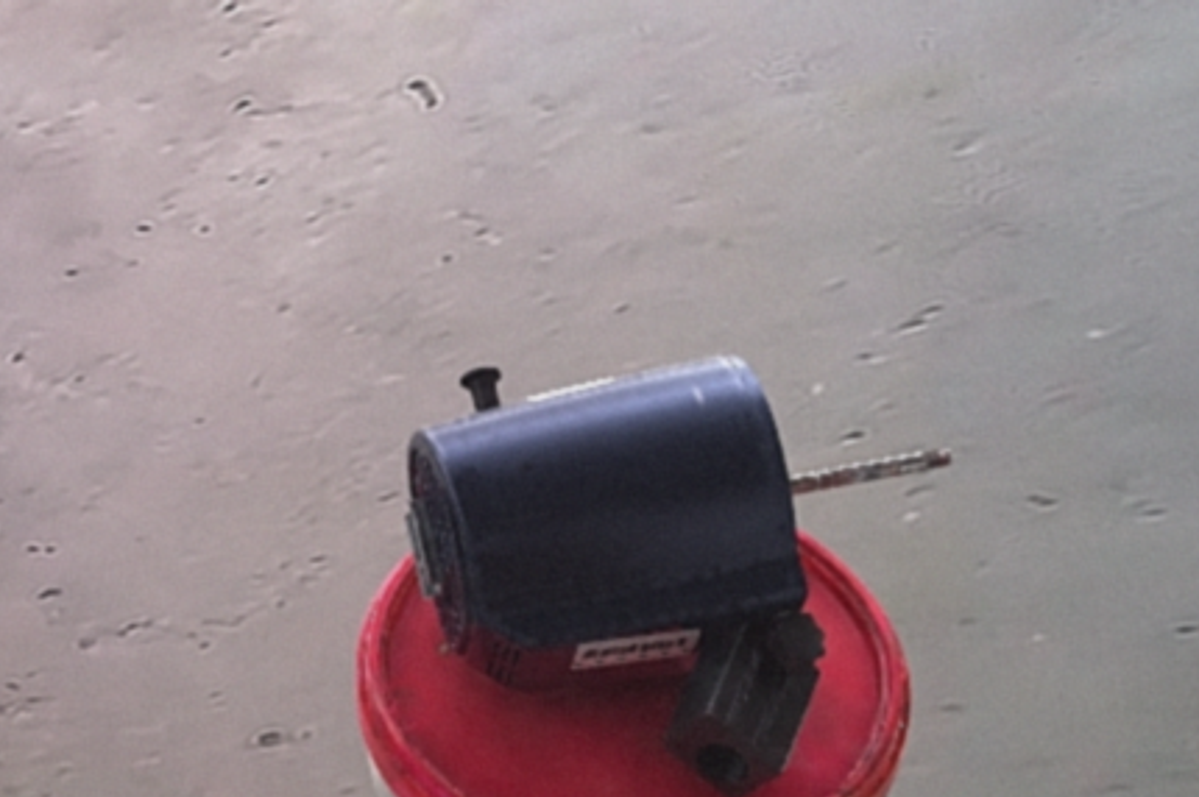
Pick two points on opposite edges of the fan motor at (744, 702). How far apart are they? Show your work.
True span ≈ 7.4 cm
Endpoints: (710, 785), (783, 613)
Apparent span = √((783 − 710)² + (785 − 613)²) = 187 px
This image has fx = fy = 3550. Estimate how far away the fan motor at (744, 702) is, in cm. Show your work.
Distance = focal length × true span / apparent span = 3550 × 7.4 / 187 = 140.5 cm
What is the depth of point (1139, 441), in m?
1.94
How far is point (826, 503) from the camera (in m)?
1.90
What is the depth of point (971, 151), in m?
2.13
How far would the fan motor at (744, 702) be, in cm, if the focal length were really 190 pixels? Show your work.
Distance = focal length × true span / apparent span = 190 × 7.4 / 187 = 7.5 cm
